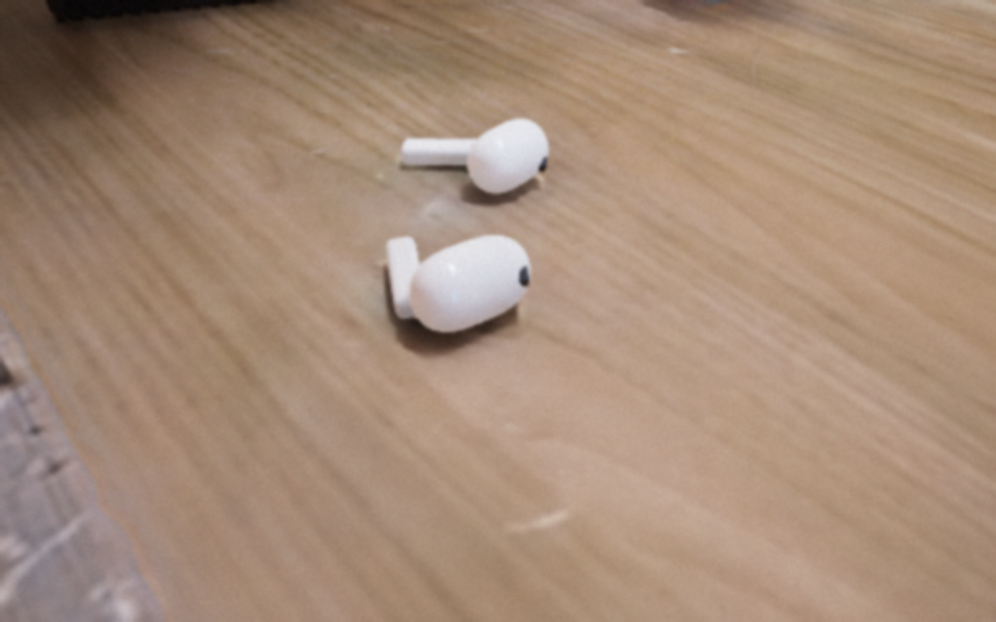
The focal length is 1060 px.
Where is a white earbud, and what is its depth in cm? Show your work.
Position in the image: (493, 284)
Edges: (391, 285), (528, 282)
Size in the image = sqrt((528 - 391)^2 + (285 - 282)^2) = 137 px
Physical size ≈ 2.8 cm
Depth = focal length * physical size / size in the image = 1060 * 2.8 / 137 = 21.7 cm
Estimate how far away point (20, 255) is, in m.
0.23
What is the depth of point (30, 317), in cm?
20.8
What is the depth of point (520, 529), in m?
0.16
